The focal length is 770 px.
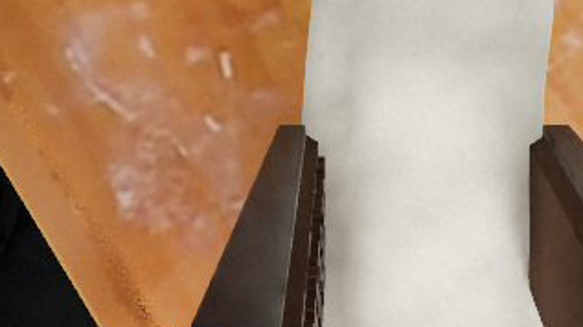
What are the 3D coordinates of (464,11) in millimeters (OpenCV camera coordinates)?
(25, -22, 107)

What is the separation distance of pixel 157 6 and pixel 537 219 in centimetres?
22.6

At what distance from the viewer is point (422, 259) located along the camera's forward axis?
10.8cm

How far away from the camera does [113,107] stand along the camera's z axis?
305 mm

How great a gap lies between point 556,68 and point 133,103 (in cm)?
16.6

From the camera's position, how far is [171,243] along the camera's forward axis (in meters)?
0.30

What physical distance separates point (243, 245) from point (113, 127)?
0.747 feet

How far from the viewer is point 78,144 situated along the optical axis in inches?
12.03

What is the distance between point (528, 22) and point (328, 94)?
0.03 meters

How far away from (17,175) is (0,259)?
1.618ft

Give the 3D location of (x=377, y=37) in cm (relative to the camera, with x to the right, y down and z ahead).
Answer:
(1.2, -1.8, 10.6)

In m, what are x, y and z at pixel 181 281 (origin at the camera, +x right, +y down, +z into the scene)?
(-0.042, 0.046, 0.302)

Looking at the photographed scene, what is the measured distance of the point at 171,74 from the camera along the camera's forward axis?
0.30m

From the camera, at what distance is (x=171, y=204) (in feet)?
0.99

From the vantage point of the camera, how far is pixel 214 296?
0.08 m

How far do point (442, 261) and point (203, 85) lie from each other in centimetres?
20.7

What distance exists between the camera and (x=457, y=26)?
0.11 m

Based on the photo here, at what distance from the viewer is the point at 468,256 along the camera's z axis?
109 millimetres
